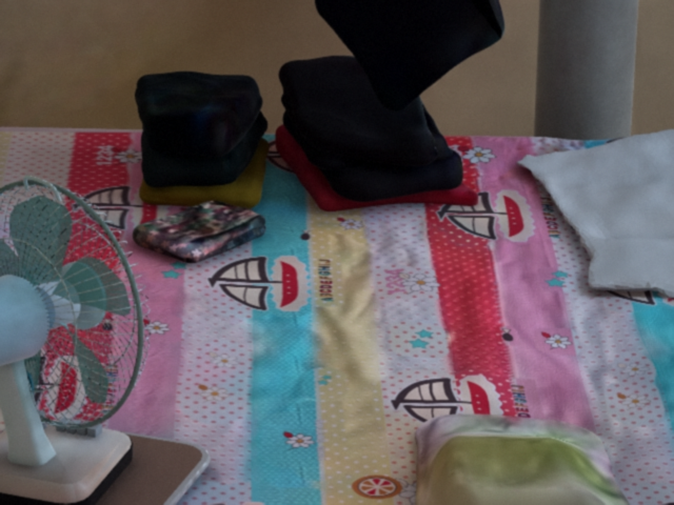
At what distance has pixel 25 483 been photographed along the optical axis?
11.496 feet

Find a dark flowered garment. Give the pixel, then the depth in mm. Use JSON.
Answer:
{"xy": [182, 237], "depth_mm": 4275}

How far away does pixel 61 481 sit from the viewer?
3495mm

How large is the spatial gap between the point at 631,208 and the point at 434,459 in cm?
97.1

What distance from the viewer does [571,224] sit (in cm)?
440.5

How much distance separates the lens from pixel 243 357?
3980 mm

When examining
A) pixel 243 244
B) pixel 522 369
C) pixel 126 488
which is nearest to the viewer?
pixel 126 488

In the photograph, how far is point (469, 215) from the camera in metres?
4.45

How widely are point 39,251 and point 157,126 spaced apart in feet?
3.29

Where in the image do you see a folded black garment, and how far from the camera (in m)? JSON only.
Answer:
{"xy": [180, 104], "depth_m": 4.445}

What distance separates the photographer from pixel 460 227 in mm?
4412

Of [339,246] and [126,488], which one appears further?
[339,246]

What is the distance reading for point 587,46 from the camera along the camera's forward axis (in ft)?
16.00

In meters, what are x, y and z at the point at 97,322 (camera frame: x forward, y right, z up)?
(3.396, -0.298, -0.087)

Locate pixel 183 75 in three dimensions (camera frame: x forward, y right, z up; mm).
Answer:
(4589, -258, 299)

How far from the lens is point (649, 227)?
4401 mm

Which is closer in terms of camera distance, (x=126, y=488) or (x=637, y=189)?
(x=126, y=488)

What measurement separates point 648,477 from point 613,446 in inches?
4.42

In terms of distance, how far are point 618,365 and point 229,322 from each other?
0.58m
